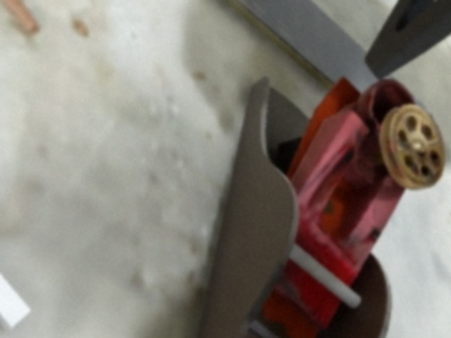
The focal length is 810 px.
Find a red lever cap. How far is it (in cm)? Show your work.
Location: (377, 125)
Edges: (315, 136), (397, 204)
Span in the image = sqrt((397 - 315)^2 + (204 - 136)^2) = 107 px
Physical span: about 3.8 cm
Depth = focal length * physical span / span in the image = 810 * 3.8 / 107 = 28.8 cm
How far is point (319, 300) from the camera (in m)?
0.267
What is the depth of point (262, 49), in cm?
35.2
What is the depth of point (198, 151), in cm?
28.1
